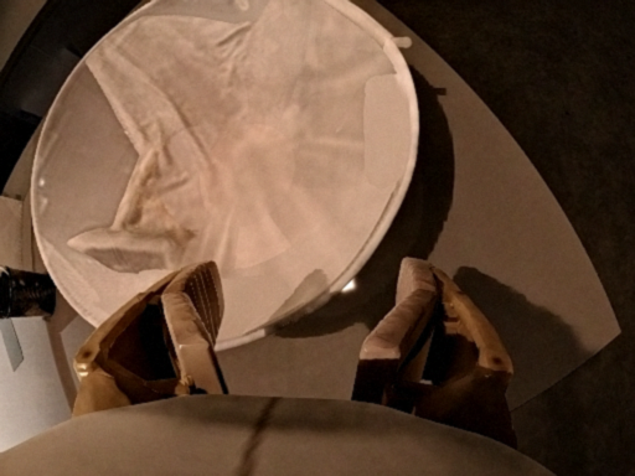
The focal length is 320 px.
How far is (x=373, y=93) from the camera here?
0.22 meters

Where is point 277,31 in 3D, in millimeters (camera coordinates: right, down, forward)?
(-37, -190, 248)

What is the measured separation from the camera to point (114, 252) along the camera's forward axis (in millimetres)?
229

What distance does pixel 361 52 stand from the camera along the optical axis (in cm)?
21.5

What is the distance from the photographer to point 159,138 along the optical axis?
0.28 metres

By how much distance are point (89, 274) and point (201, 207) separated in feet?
0.40

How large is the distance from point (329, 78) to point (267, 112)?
0.224 ft

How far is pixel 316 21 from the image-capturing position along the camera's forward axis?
22.6cm

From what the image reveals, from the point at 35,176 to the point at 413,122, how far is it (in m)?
0.31

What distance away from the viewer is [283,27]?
0.24 meters

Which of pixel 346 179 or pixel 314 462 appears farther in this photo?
pixel 346 179

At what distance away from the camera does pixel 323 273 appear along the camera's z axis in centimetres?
19.5

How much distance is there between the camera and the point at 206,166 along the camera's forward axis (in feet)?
0.96

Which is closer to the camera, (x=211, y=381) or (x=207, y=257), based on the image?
(x=211, y=381)

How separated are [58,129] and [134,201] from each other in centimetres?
10.8

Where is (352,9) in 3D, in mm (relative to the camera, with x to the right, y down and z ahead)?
(27, -172, 195)

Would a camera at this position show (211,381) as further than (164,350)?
No
